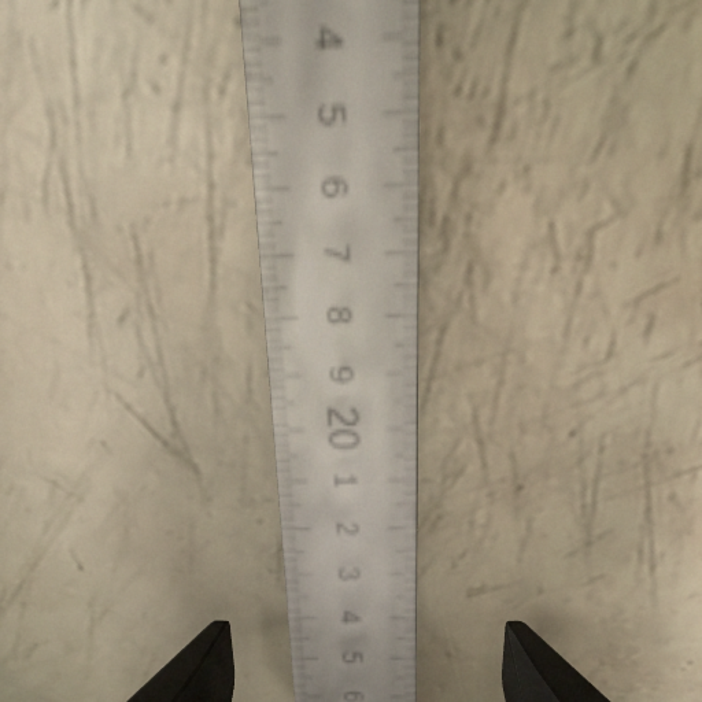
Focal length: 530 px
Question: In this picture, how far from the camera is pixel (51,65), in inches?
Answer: about 3.1 inches

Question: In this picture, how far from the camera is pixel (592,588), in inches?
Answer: about 4.0 inches

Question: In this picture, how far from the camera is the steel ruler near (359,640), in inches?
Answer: about 4.2 inches

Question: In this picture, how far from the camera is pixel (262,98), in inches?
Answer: about 3.1 inches

